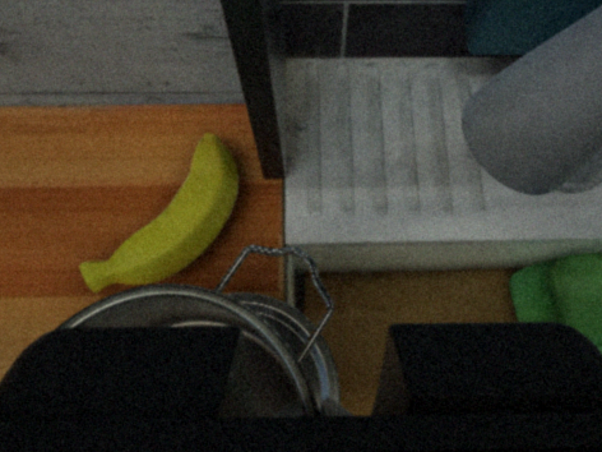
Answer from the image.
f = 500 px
In this photo, of the spot at pixel <328, 259> and the spot at pixel <75, 286>, the one closer to the camera is the spot at pixel <75, 286>.
The yellow banana at pixel <214, 185> appears at a camera distance of 25 cm.
The camera is separated from the spot at pixel <211, 46> by 24 cm.
The spot at pixel <311, 448> appears at a camera distance of 4 cm.
From the viewpoint of this photo, the spot at pixel <82, 294> is 27 cm away.
The spot at pixel <282, 231> has a depth from the camera of 27 cm.
The vector from the spot at pixel <328, 259> to the yellow banana at pixel <214, 185> has a length of 11 cm.
Between the spot at pixel <333, 141> and the spot at pixel <75, 286>, the distance is 16 cm.
